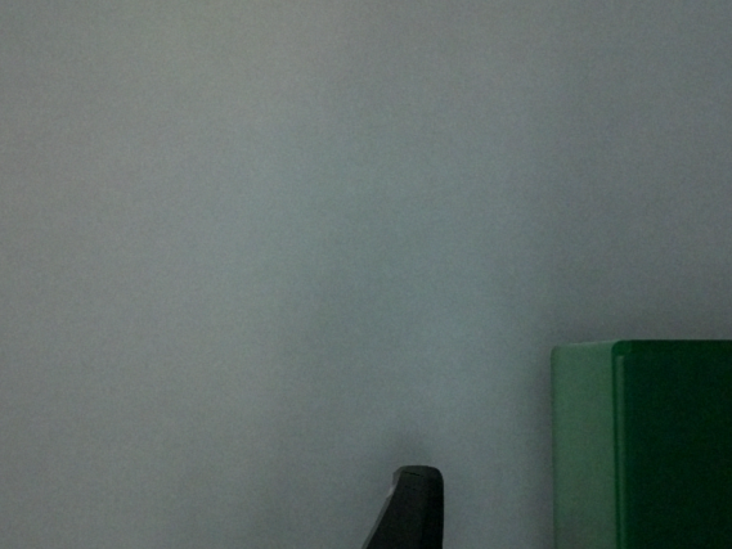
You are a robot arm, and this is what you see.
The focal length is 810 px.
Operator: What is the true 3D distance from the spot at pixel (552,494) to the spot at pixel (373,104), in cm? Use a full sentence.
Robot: The distance from the spot at pixel (552,494) to the spot at pixel (373,104) is 7.5 centimetres.
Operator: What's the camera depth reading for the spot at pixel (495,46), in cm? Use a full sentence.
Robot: Looking through the camera, the spot at pixel (495,46) is about 14.7 centimetres away.
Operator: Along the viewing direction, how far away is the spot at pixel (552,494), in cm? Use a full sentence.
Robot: Along the camera's viewing axis, the spot at pixel (552,494) is 13.8 centimetres out.
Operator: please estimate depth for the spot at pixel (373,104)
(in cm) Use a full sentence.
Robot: The depth of the spot at pixel (373,104) is 14.8 centimetres.
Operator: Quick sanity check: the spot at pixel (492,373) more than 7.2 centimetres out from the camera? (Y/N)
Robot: Y
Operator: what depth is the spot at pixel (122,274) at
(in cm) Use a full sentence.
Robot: The camera is separated from the spot at pixel (122,274) by 14.8 centimetres.
